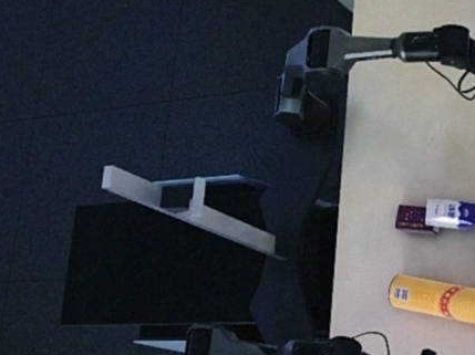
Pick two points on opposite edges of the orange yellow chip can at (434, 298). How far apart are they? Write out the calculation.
True span ≈ 6.5 cm
Opposite edges: (432, 314), (438, 282)
Span in pixels = √((438 - 432)² + (314 - 282)²) = 33 px
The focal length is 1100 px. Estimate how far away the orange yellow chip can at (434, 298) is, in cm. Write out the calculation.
Distance from the camera = focal length × true span / span in pixels = 1100 × 6.5 / 33 = 216.7 cm
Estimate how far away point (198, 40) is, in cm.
374.3
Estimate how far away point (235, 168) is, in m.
3.52
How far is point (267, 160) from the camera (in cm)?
346.9
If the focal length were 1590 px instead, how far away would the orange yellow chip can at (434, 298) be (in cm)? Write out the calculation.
Distance from the camera = focal length × true span / span in pixels = 1590 × 6.5 / 33 = 313.2 cm
